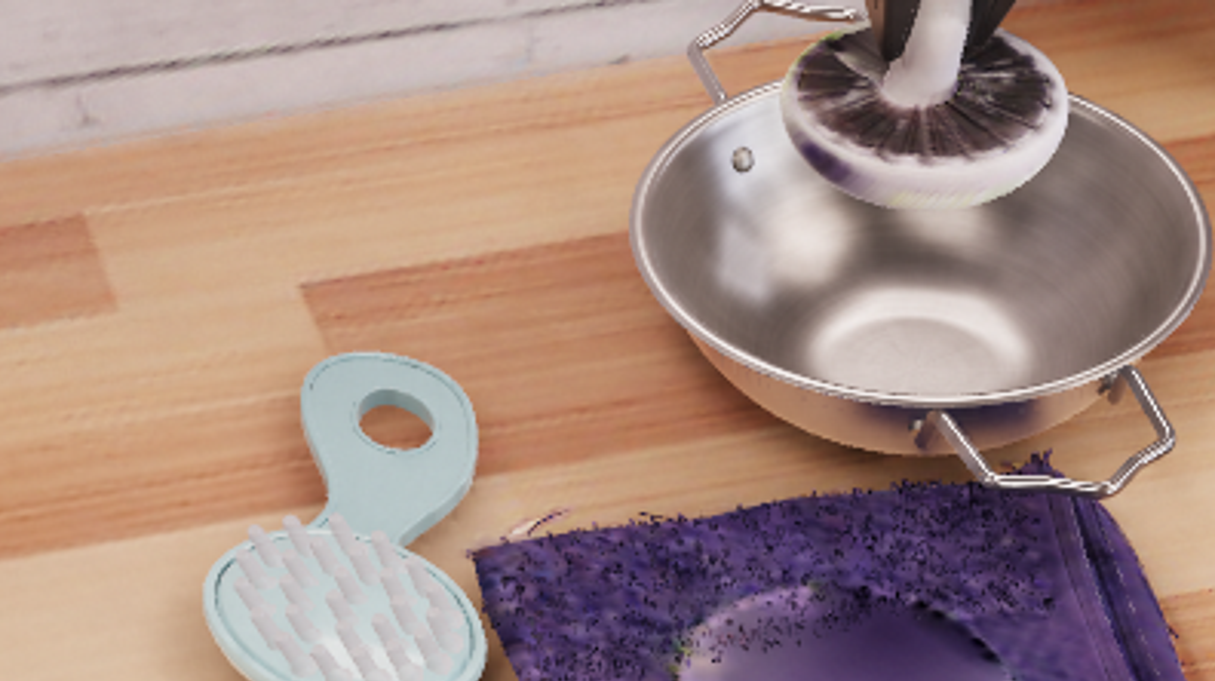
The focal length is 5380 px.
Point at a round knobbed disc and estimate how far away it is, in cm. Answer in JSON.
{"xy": [1001, 127], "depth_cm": 88.3}
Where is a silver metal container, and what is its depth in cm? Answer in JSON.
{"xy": [977, 366], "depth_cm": 93.0}
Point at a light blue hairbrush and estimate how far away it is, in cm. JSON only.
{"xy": [286, 630], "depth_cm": 85.3}
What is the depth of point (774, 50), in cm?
100.3
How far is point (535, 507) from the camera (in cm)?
89.8
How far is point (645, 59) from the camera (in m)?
0.998
